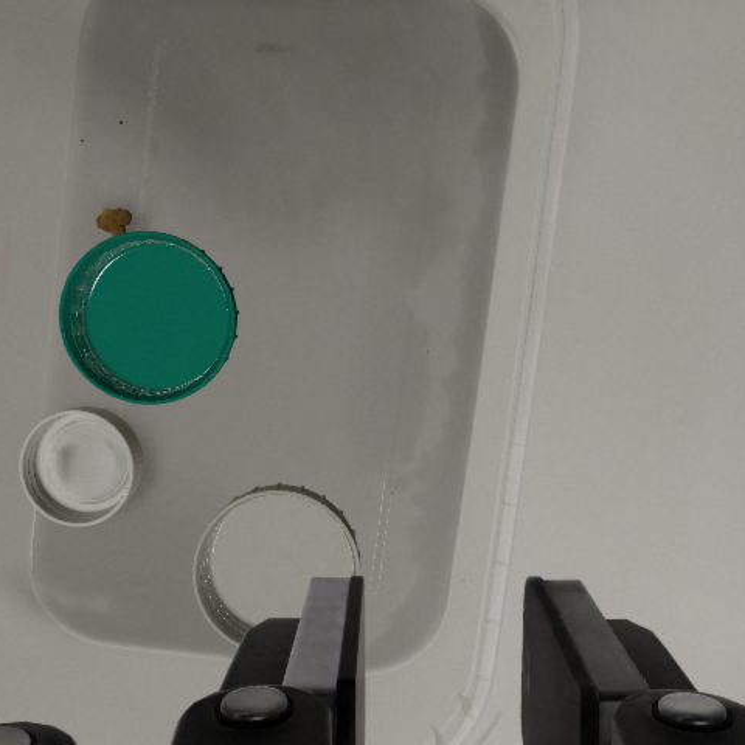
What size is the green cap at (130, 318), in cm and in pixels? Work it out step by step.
Physical size ≈ 4.1 cm
Edges: (59, 318), (237, 318)
Apparent size = 237 − 59 = 178 px
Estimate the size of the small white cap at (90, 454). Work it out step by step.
Physical size ≈ 2.9 cm
Edges: (36, 508), (124, 421)
Apparent size = √((124 − 36)² + (508 − 421)²) = 124 px
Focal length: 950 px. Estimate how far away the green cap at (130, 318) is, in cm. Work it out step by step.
Depth = focal length × physical size ÷ apparent size = 950 × 4.1 ÷ 178 = 21.9 cm
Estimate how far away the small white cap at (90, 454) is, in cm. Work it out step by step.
Depth = focal length × physical size ÷ apparent size = 950 × 2.9 ÷ 124 = 22.2 cm
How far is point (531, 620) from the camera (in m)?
0.111
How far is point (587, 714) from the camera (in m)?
0.082
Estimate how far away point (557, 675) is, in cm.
9.3
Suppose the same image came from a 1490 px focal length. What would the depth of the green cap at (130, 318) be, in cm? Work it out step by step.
Depth = focal length × physical size ÷ apparent size = 1490 × 4.1 ÷ 178 = 34.3 cm
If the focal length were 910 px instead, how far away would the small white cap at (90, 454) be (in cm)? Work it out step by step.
Depth = focal length × physical size ÷ apparent size = 910 × 2.9 ÷ 124 = 21.3 cm
